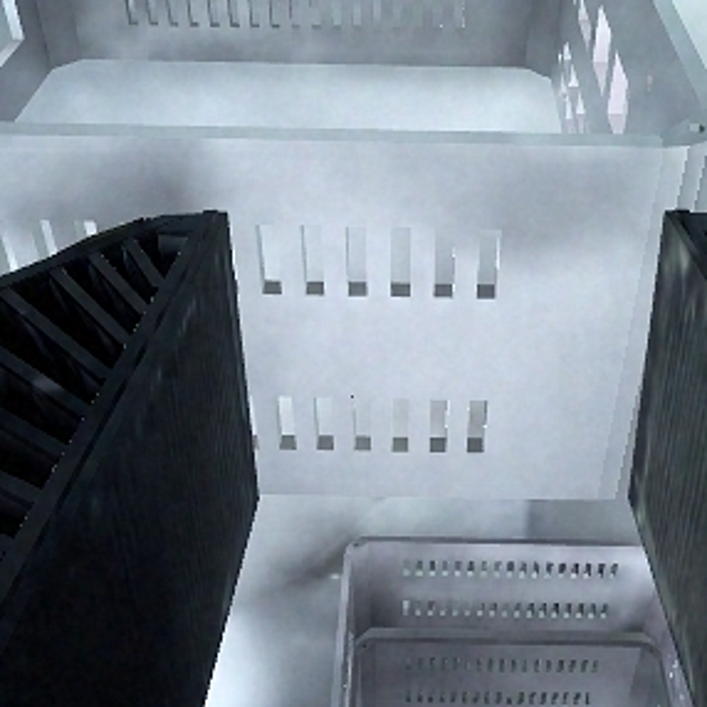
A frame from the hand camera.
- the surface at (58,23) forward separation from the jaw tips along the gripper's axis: 17 centimetres.
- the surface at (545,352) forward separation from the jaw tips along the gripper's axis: 4 centimetres.
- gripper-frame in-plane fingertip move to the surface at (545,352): 2 centimetres to the right; 2 centimetres down.
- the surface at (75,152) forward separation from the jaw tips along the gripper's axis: 3 centimetres.
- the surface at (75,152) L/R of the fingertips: Left.
